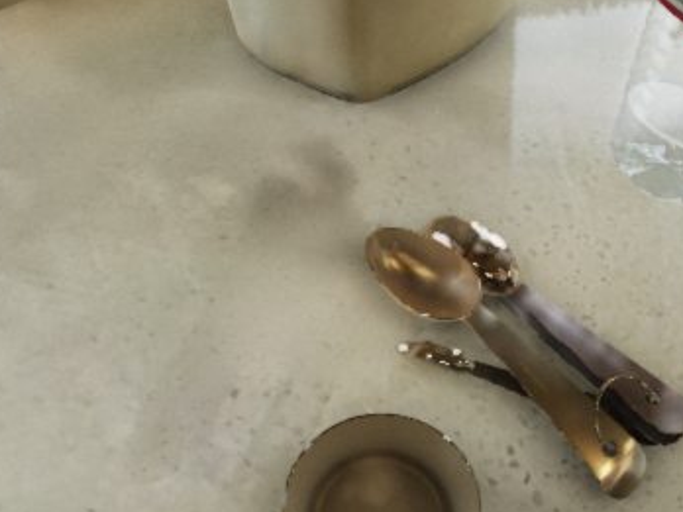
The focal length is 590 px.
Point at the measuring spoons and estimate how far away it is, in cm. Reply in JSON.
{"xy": [460, 271], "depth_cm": 23.0}
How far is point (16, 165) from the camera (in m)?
0.278
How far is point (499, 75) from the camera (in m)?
0.334
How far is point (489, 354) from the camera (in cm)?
22.2
